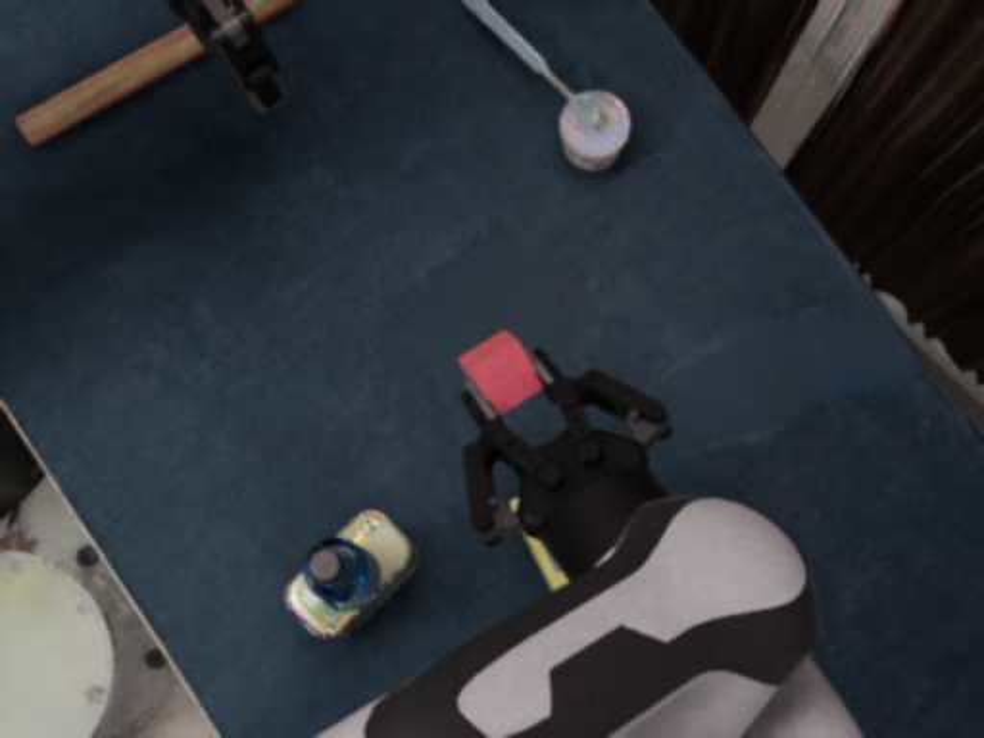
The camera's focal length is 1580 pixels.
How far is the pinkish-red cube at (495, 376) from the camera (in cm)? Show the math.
Real size ≈ 3.5 cm
Edges: (478, 387), (528, 356)
Size in pixels = sqrt((528 - 478)^2 + (387 - 356)^2) = 59 px
Distance from the camera = focal length * real size / size in pixels = 1580 * 3.5 / 59 = 93.7 cm
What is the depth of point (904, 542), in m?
1.18
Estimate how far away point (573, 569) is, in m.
0.87
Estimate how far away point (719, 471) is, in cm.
118.9
